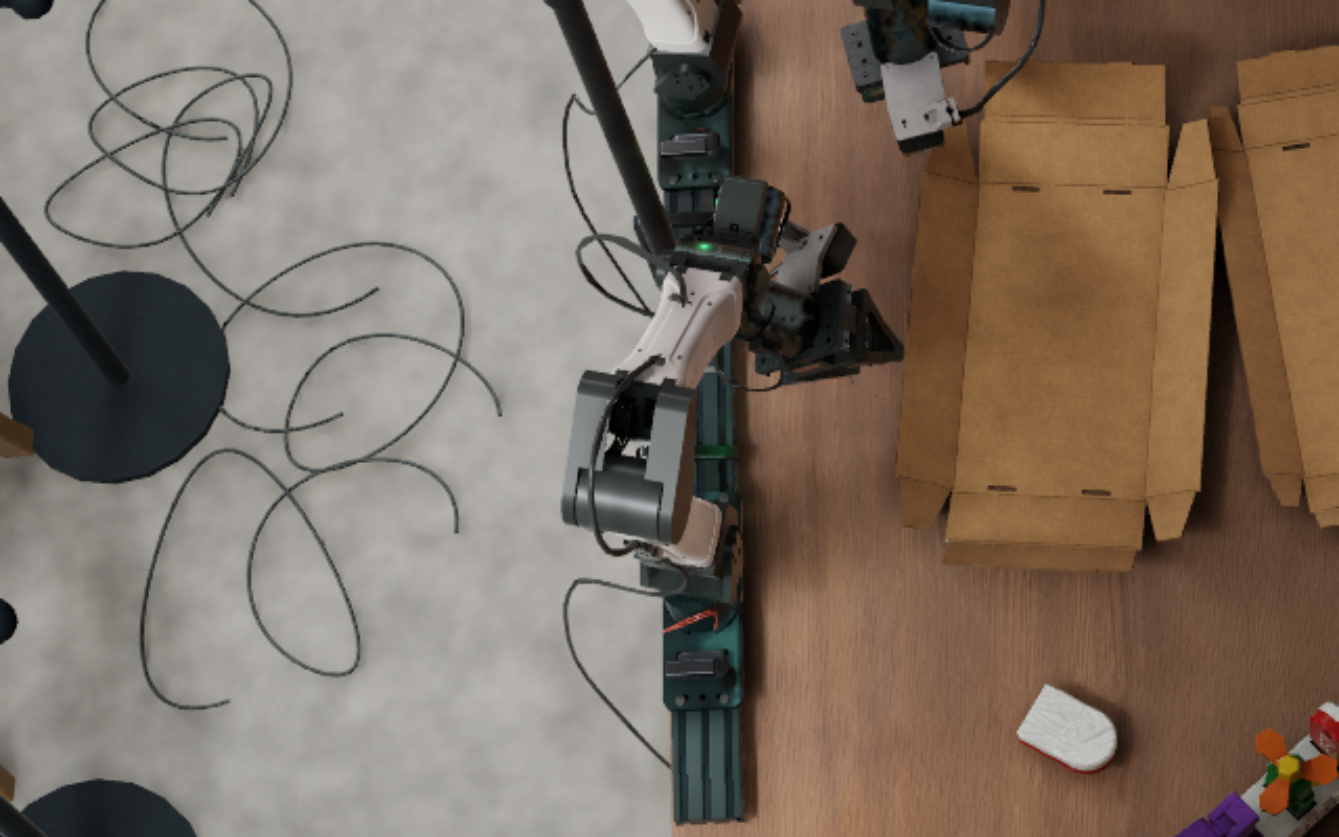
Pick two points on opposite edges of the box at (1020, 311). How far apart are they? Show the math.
Actual size ≈ 26.8 cm
Edge pixels: (910, 305), (1211, 323)
Size in the image = √((1211 − 910)² + (323 − 305)²) = 302 px
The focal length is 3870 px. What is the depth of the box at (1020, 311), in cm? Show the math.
Depth = focal length × actual size / size in the image = 3870 × 26.8 / 302 = 343.4 cm
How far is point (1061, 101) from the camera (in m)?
3.509
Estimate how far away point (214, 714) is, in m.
4.259
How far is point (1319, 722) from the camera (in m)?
3.188
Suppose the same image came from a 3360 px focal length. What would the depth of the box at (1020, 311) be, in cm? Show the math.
Depth = focal length × actual size / size in the image = 3360 × 26.8 / 302 = 298.2 cm
